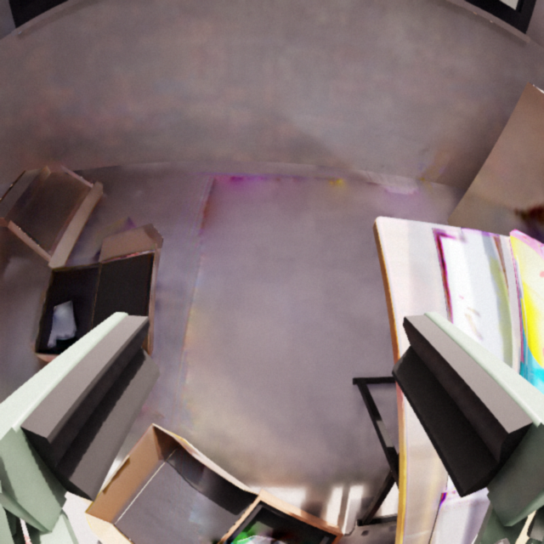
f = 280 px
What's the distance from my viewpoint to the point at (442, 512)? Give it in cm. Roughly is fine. 19 cm
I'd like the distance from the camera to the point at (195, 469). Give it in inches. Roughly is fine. 22 in
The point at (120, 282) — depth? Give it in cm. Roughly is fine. 78 cm
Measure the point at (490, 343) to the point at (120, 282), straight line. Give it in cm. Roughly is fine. 92 cm
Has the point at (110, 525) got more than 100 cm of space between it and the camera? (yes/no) No
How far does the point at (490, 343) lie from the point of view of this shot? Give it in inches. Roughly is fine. 12 in
